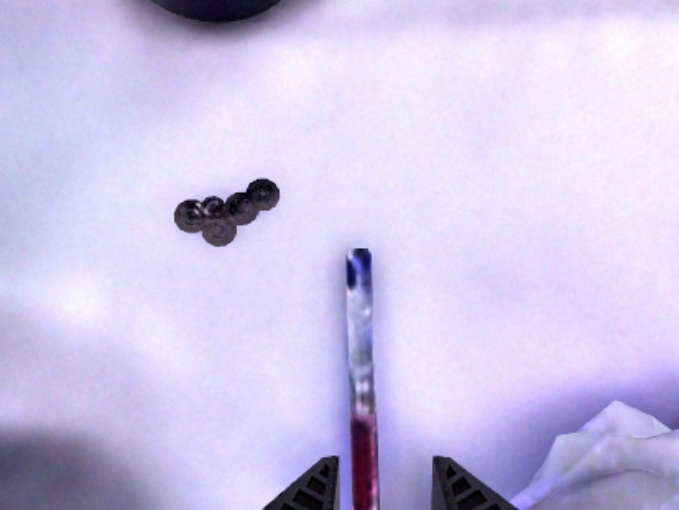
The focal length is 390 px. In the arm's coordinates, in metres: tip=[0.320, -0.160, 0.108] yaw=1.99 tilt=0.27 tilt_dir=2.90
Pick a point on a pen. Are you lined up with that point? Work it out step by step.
Pen: at (357, 300)
Where the gripper would land: (372, 471)
Error right in the picture ≈ -0.005 m
Error up in the picture ≈ 0.051 m
Picture right, in the arm's axes = (cos(yaw), sin(yaw)) = (cos(1.99), sin(1.99)) = (-0.407, 0.913)
Picture up, in the arm's axes = (-sin(yaw), cos(yaw)) = (-0.913, -0.407)
Move = error right * picture right + error up * picture up = -0.005 * (-0.407, 0.913) + 0.051 * (-0.913, -0.407) = (-0.045, -0.025) m
Goal = tip + move = (0.320, -0.160) + (-0.045, -0.025) = (0.275, -0.185) m
Distance to move = sqrt((-0.045)^2 + (-0.025)^2) = 0.051 m
Lined up (within 0.02 m)? 0.051 >= 0.02, so no
